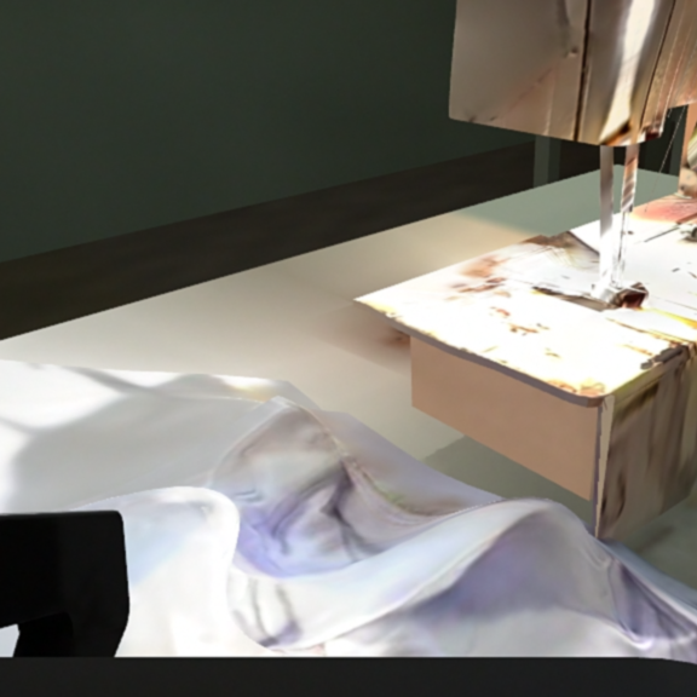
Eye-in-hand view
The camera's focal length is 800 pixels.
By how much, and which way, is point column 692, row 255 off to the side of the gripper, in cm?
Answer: My estimate is 13.6 cm to the right.
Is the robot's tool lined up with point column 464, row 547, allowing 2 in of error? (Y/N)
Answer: N.
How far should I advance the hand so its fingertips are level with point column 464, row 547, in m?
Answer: About 0.185 m, forward only.
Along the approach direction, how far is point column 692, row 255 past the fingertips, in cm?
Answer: Around 35.7 cm forward.
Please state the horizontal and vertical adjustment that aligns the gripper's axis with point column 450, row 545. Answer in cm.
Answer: To center point column 450, row 545 on the tool axis, the gripper moves 0.2 cm to the left and 8.6 cm down.
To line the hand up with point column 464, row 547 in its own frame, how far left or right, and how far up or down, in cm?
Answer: It's 0.3 cm to the right and 8.6 cm down in the gripper's frame.
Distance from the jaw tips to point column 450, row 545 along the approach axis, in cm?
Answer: About 18.8 cm, forward only.
